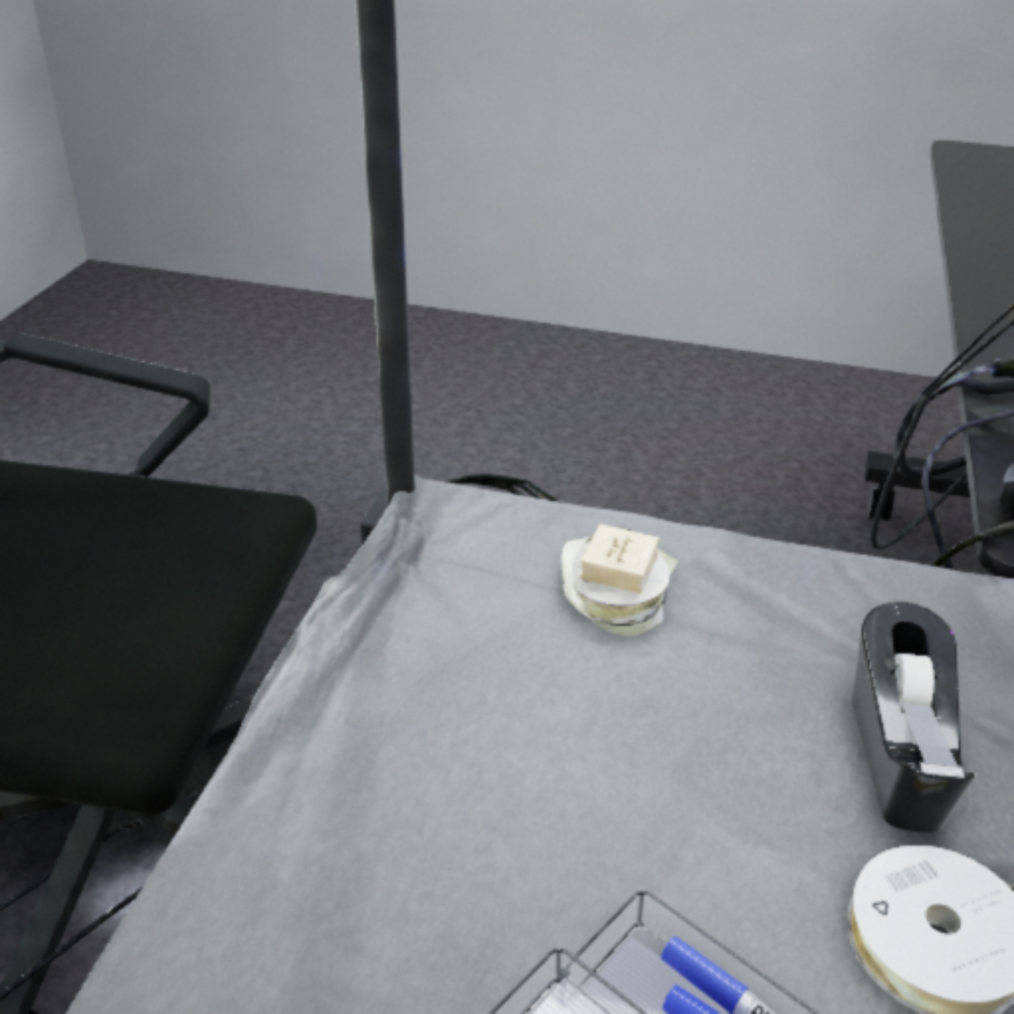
So how long's the black tape dispenser at column 908, row 781 (centimetres)?
About 16.1 centimetres.
Do you know how wide the tan wooden block at column 622, row 567 is (centimetres)?
About 5.6 centimetres.
Measure the width of the black tape dispenser at column 908, row 781 from the image. (in centimetres)
About 6.9 centimetres.
distance camera the tape roll at column 915, row 672
(in centimetres)
About 73.7 centimetres.
what depth is the black tape dispenser at column 908, row 781 at
(in centimetres)
About 67.6 centimetres.
